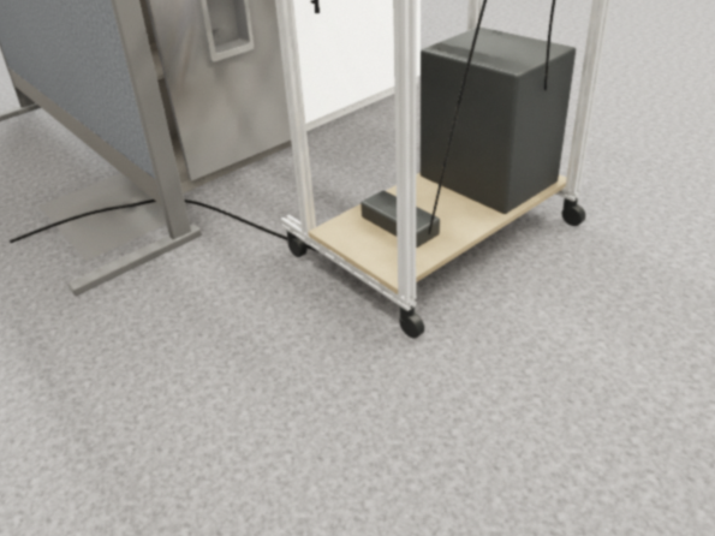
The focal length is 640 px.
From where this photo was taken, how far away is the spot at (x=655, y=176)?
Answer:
141 cm
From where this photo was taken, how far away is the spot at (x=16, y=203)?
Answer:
144 cm
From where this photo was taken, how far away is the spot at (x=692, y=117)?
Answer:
161 cm
